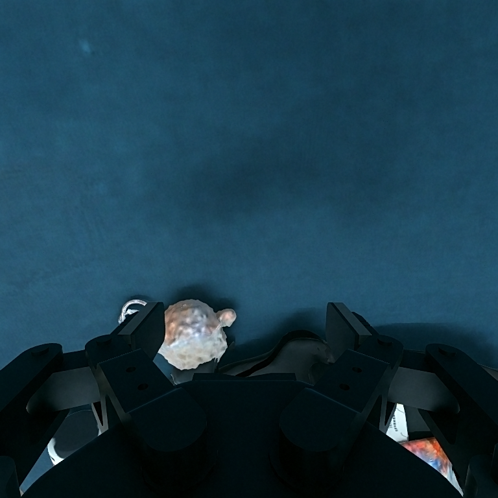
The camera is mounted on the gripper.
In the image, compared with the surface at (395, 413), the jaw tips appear higher.
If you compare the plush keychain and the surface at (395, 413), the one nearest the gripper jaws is the plush keychain.
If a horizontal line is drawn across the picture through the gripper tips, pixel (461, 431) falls below it.
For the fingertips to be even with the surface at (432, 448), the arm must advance 10.3 centimetres.
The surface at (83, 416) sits 27.5 centimetres from the gripper's fingertips.
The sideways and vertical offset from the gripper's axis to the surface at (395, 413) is 15.3 centimetres right and 15.6 centimetres down.
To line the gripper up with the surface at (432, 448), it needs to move 19.7 centimetres right.
